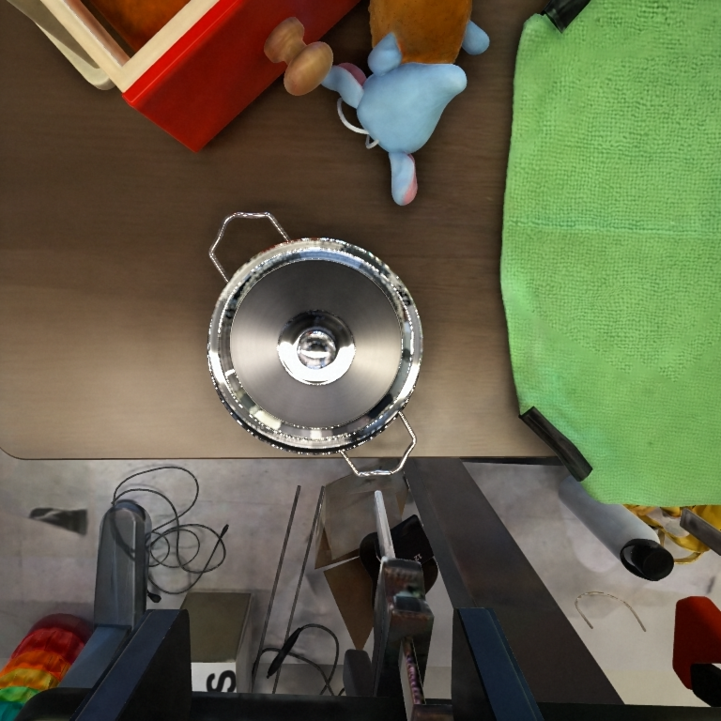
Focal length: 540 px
Operator: Depth estimate for the silver pot lid seen at (287, 329), please. (in mm)
Robot: 244
Operator: what is distance of the plush toy seen at (404, 65) to the camera
(in mm)
Robot: 234
Operator: From the plush toy seen at (404, 65), how far is the silver pot lid seen at (287, 329)? (in mm)
Robot: 126
Operator: For the spot at (69, 598) and the spot at (67, 186), which is farther from the camera?
Robot: spot at (69, 598)
Operator: What's the z-distance of the spot at (686, 28) from the camera? (in mm)
Robot: 260
Operator: Please identify which of the spot at (433, 653) and the spot at (339, 454) is nearest the camera.
Robot: spot at (339, 454)
